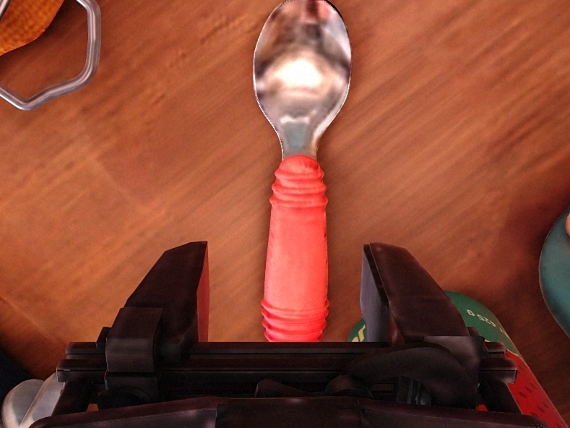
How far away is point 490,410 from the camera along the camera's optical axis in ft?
0.396

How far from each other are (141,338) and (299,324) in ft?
0.309

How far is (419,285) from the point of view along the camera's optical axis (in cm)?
14.2

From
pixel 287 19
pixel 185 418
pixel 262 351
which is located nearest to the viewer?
pixel 185 418

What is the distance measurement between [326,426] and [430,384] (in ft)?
0.086

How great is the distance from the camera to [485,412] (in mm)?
111

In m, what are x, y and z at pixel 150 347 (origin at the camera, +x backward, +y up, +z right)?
(-0.118, -0.027, -0.028)

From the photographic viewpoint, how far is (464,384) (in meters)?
0.117

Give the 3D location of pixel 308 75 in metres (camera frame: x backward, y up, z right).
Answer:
(-0.184, 0.044, 0.008)

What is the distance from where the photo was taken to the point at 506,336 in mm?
208

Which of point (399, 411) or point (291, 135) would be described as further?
point (291, 135)

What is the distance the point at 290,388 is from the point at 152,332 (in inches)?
1.22

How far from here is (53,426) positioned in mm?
107

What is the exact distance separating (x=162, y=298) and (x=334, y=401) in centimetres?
5.0

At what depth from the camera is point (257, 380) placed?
0.412 feet

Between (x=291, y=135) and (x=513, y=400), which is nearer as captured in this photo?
(x=513, y=400)

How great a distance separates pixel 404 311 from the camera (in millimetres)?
130
